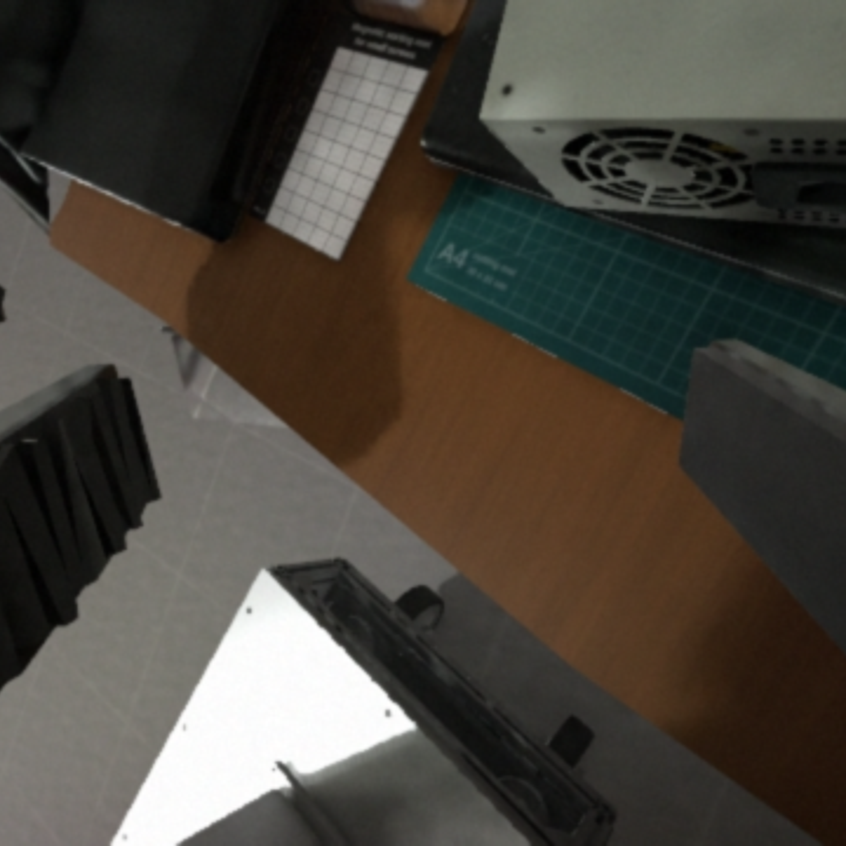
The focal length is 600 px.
Align with the white grid screw mat at pixel column 323, row 182: left or right? Tell me briefly.
It's left for the white grid screw mat at pixel column 323, row 182.
From the wrist camera view, how far is the surface at column 485, row 203 from the fingertips? Tell me briefly.
I estimate 11.1 inches.
how far is the white grid screw mat at pixel column 323, row 182 off the gripper line vertically in the hand cam
Tell me briefly.
Go 1.1 inches up.
please estimate depth for the white grid screw mat at pixel column 323, row 182
Tell me briefly.
15.7 inches or so.
